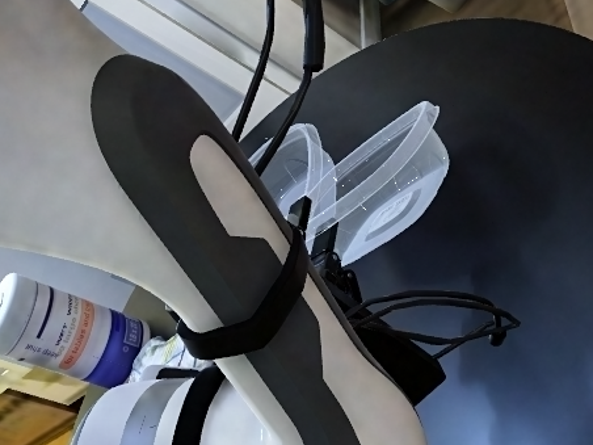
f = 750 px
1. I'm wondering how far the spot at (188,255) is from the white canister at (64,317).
roughly 82.5 centimeters
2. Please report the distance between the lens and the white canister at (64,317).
roughly 102.1 centimeters
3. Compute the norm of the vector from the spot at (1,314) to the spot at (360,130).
roughly 51.9 centimeters
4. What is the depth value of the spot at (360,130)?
roughly 86.9 centimeters
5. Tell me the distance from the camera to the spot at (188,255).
roughly 25.3 centimeters
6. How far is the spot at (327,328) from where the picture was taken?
roughly 30.6 centimeters
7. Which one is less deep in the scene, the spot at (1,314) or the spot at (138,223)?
the spot at (138,223)
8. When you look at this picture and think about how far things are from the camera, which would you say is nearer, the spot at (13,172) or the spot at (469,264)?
the spot at (13,172)
